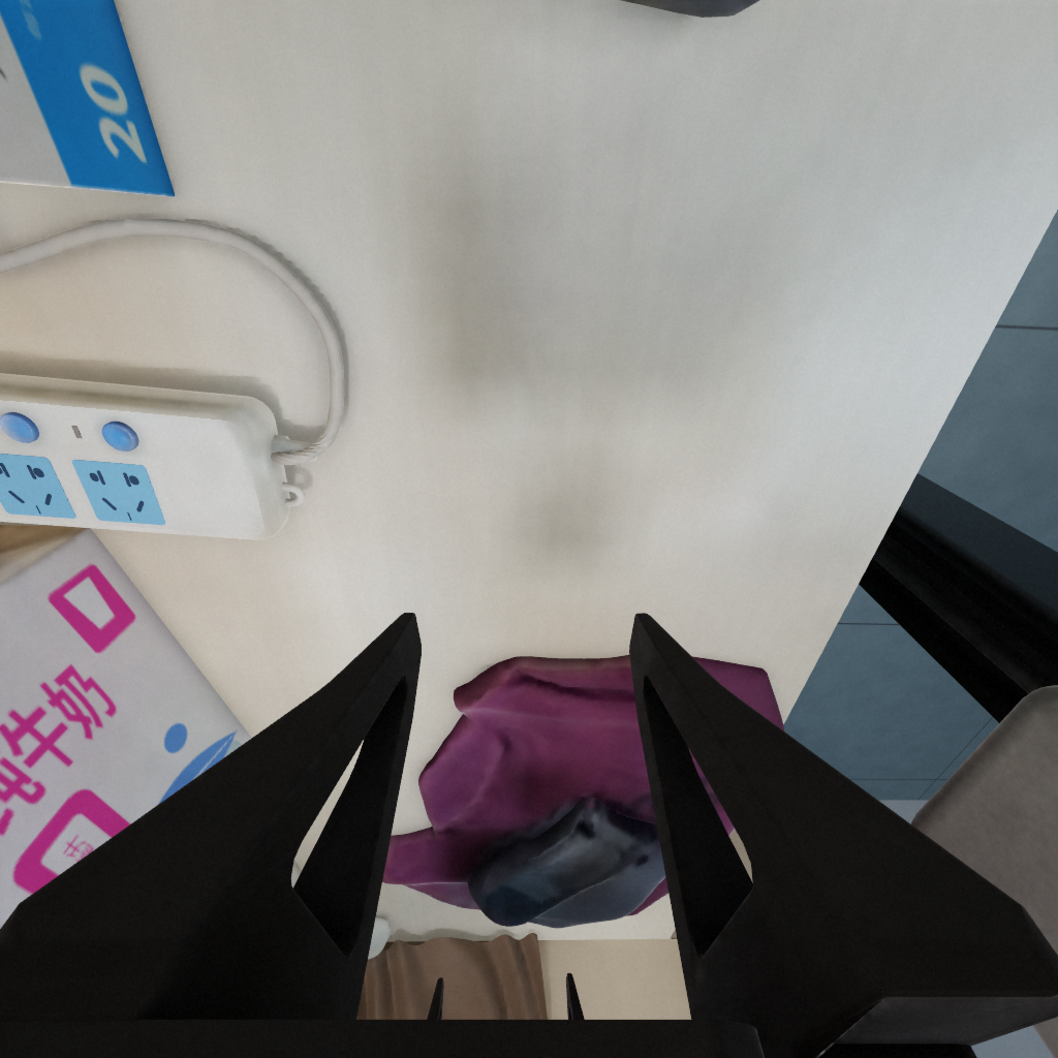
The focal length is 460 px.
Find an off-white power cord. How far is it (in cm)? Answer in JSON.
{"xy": [320, 446], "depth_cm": 22.3}
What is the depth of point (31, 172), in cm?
12.8
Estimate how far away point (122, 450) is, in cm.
20.7
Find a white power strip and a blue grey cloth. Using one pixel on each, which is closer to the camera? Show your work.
White power strip: at (162, 456), depth ≈ 21.2 cm
Blue grey cloth: at (540, 873), depth ≈ 42.1 cm
Compare the depths: 21.2 < 42.1
Answer: white power strip
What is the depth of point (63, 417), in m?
0.201
